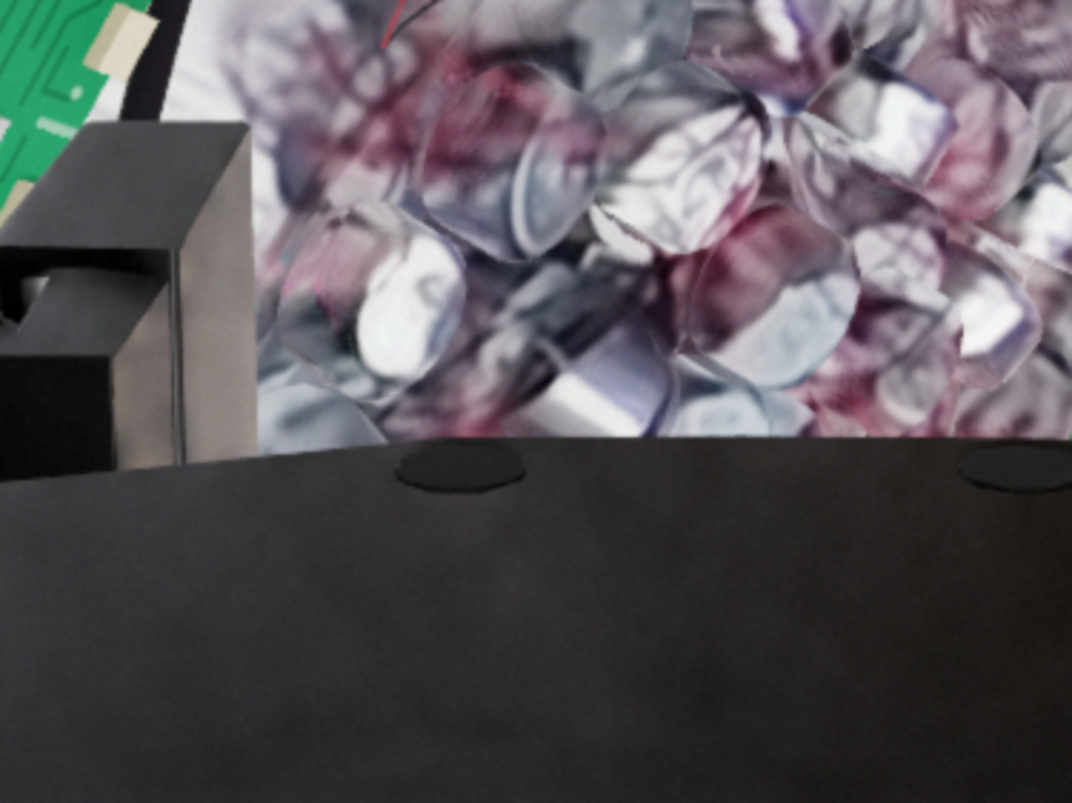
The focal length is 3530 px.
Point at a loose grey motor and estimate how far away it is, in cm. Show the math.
Pixel: (373, 261)
Edges: (321, 376), (422, 225)
Apparent span = √((422 − 321)² + (376 − 225)²) = 182 px
Physical span ≈ 2.3 cm
Distance = focal length × physical span / apparent span = 3530 × 2.3 / 182 = 44.6 cm
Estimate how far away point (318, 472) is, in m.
0.101
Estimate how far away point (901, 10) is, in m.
0.524
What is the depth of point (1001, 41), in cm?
57.1
